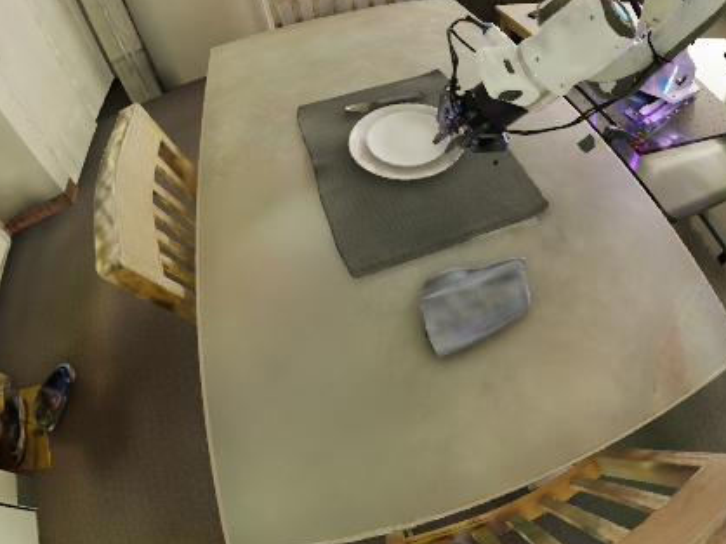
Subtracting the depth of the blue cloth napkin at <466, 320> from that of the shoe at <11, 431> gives 27.0 inches.
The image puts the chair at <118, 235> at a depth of 19.1 inches.
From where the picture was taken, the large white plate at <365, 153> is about 25.8 inches away.
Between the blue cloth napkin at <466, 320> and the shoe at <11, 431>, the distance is 72.3 inches.
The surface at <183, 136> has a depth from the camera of 80.0 inches.
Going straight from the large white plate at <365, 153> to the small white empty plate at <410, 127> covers 3.9 inches.
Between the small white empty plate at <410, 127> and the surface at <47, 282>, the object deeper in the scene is the surface at <47, 282>.
